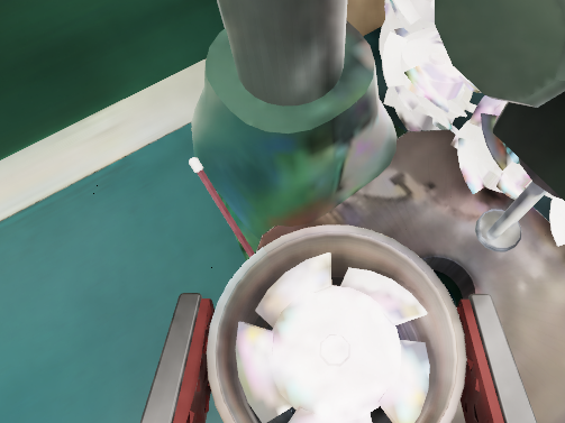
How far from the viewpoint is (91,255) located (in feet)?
0.788

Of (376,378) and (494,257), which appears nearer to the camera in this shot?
(376,378)

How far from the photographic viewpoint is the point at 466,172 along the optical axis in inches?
7.77

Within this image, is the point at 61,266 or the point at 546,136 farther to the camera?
the point at 61,266

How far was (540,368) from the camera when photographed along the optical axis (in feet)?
0.560

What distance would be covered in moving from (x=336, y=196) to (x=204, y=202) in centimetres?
7.9

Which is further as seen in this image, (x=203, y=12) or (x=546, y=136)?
(x=203, y=12)

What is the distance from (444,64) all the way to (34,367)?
232 mm

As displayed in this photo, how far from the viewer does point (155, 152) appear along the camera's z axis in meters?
0.263

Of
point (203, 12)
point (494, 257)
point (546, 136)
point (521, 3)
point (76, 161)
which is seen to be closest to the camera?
point (521, 3)

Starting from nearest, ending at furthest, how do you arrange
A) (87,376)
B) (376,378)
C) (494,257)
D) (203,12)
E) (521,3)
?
(521,3) < (376,378) < (494,257) < (87,376) < (203,12)

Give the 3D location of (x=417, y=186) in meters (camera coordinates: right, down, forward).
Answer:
(0.063, -0.011, 0.208)

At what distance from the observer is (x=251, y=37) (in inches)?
5.66

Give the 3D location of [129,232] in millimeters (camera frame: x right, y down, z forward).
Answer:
(-78, 11, 243)

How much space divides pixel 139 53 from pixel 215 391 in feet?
0.830

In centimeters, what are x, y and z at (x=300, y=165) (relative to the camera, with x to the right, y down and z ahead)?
(0.7, -1.8, 18.0)

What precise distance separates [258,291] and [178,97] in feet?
0.602

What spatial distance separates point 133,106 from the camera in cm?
27.6

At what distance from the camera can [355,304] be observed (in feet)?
0.371

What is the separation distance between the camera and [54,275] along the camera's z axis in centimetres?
23.7

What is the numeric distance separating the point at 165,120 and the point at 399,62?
0.455 feet

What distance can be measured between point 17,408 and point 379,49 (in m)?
0.268

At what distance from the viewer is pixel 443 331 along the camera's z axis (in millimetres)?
106
